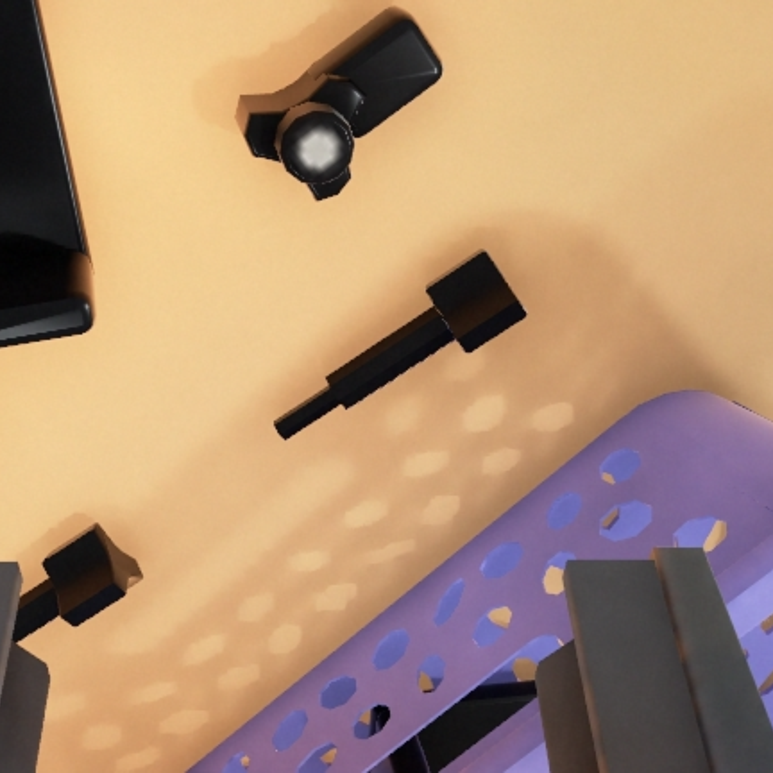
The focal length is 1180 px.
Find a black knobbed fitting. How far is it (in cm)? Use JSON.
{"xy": [328, 108], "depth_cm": 16.7}
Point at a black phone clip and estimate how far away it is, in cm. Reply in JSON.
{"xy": [6, 178], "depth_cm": 17.2}
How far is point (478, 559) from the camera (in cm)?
21.9
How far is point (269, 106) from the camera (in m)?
0.170
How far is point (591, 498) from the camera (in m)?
0.206
